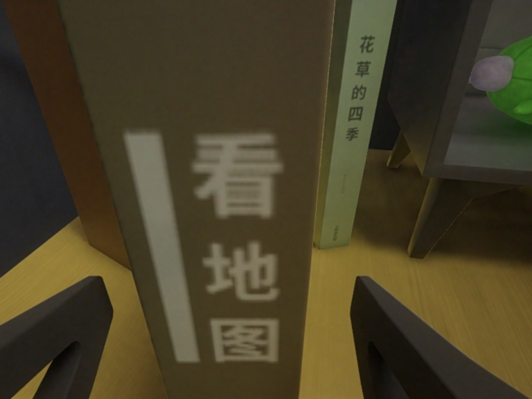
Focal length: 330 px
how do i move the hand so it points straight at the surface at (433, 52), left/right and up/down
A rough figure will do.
right 18 cm and up 2 cm
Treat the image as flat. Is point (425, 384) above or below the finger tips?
below
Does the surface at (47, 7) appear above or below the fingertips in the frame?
above
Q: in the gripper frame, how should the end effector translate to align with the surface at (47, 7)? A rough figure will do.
left 16 cm and up 6 cm
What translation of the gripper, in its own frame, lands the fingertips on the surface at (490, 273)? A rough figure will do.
right 27 cm, down 20 cm and forward 22 cm
